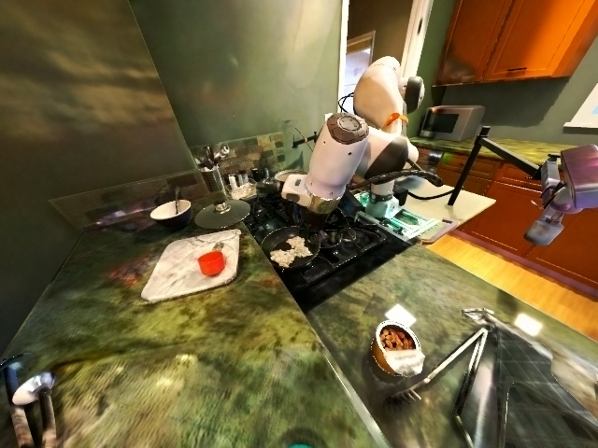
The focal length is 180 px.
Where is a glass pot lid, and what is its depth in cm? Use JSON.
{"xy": [230, 217], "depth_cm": 59.6}
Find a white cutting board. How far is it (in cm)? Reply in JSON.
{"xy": [176, 279], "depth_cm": 41.5}
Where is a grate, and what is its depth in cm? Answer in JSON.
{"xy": [329, 268], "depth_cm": 59.0}
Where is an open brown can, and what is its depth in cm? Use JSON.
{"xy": [391, 345], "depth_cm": 38.9}
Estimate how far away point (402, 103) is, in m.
0.433
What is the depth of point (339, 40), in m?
1.255
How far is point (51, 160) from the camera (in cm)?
52.6
